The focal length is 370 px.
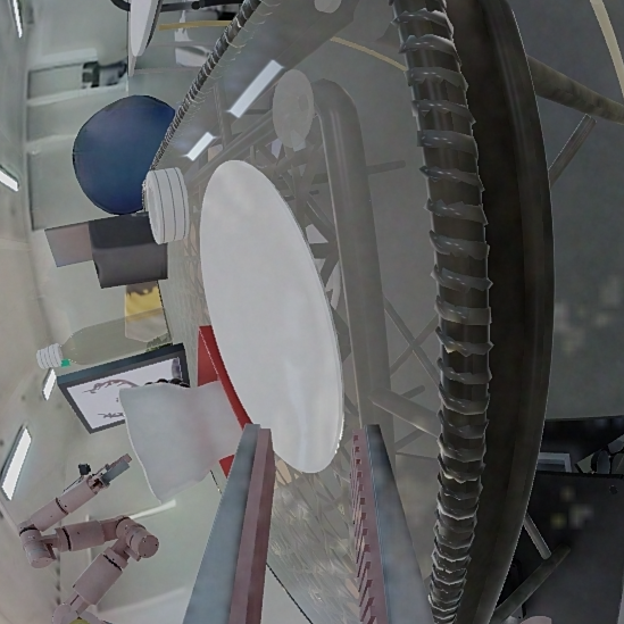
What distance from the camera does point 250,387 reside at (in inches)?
8.72

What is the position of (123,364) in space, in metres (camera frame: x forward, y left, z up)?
(0.456, 0.260, -0.072)

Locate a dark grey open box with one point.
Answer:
(132, 256)

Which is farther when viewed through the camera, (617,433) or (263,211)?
(617,433)

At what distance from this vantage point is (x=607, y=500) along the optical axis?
0.319 meters

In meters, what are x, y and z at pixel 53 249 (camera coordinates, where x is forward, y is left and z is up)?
(0.417, 0.358, 0.085)

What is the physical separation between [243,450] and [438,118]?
93 mm

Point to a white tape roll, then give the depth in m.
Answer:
(161, 184), 0.279 m

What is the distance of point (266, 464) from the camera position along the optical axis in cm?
8.5

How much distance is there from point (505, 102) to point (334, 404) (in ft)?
0.381

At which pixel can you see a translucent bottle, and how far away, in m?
(147, 335), 0.560 m

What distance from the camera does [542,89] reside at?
0.160m

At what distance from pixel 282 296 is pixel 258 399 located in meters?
0.082

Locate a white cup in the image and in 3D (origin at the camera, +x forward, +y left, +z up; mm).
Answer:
(167, 423), at (255, 110, -85)

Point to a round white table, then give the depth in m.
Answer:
(148, 5), 0.300 m

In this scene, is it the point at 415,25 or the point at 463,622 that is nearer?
the point at 415,25

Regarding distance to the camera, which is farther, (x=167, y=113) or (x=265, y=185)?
(x=167, y=113)

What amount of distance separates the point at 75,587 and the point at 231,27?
1.005 metres

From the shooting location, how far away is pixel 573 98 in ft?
0.587

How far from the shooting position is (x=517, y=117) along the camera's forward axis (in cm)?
9.1

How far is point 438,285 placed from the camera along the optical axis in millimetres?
89

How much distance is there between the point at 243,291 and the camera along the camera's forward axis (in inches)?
8.07

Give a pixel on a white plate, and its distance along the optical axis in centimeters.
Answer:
(286, 385), 18.5 centimeters
